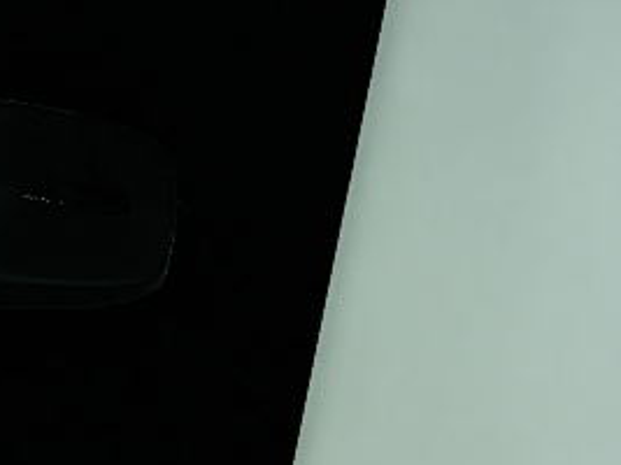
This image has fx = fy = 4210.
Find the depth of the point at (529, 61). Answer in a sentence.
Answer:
Measured from the camera, the point at (529, 61) is 1.3 meters away.
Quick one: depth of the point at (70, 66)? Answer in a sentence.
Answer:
The point at (70, 66) appears at a camera distance of 1.3 meters.
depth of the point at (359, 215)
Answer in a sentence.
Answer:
The point at (359, 215) appears at a camera distance of 1.3 meters.
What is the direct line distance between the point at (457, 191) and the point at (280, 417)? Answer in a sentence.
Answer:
The segment joining the point at (457, 191) and the point at (280, 417) has a length of 0.1 meters.
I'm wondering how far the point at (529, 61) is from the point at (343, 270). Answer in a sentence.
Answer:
The real-world distance between the point at (343, 270) and the point at (529, 61) is approximately 0.1 meters.
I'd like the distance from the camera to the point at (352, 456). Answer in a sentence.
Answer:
The estimated depth of the point at (352, 456) from the camera is 1.3 meters.
